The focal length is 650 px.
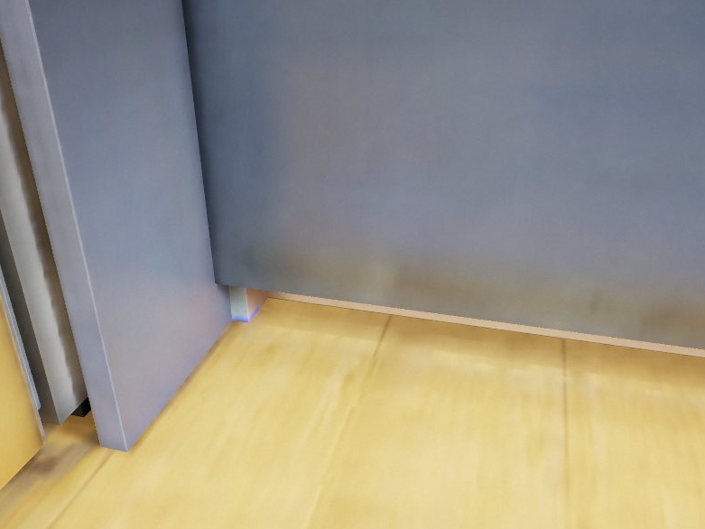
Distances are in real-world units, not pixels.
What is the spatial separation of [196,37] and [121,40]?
0.071 metres

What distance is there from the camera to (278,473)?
0.388 meters

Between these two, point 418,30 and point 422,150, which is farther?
point 422,150

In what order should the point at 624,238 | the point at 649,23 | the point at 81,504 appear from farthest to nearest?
1. the point at 624,238
2. the point at 81,504
3. the point at 649,23

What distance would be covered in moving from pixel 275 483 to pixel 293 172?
0.196m

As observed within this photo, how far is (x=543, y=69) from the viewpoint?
365 millimetres

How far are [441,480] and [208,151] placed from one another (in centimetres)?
26.1

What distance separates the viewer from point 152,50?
378 millimetres

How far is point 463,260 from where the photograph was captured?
432 mm

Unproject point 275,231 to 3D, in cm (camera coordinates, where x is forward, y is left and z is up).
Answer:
(46.1, 5.4, 2.3)

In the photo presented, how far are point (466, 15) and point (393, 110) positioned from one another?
6.9 cm

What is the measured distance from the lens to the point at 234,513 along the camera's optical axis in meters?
0.362

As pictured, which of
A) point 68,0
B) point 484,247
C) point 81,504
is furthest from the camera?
point 484,247

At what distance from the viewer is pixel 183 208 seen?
1.429 feet

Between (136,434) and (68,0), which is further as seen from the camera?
(136,434)

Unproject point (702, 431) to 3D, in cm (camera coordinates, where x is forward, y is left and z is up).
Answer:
(41.7, -22.4, -10.7)

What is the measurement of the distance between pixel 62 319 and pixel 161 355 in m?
0.073

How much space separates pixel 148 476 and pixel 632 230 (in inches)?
12.75

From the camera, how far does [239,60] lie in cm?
41.0

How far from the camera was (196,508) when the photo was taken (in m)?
0.365

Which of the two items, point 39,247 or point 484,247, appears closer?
point 39,247

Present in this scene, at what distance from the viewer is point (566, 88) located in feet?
1.202

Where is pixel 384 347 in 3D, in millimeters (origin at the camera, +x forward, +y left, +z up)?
(502, -24, -63)
